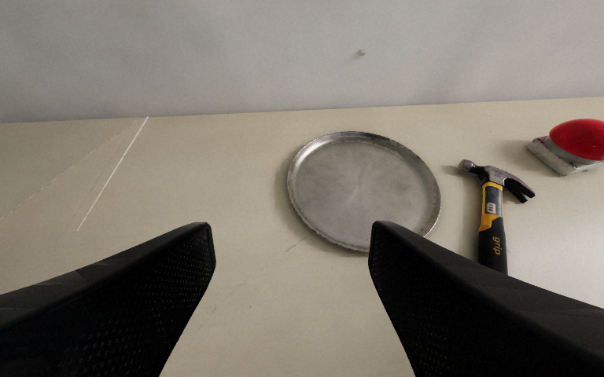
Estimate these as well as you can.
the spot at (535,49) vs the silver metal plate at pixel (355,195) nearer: The silver metal plate at pixel (355,195)
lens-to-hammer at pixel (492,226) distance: 297 millimeters
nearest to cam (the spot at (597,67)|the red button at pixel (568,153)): The red button at pixel (568,153)
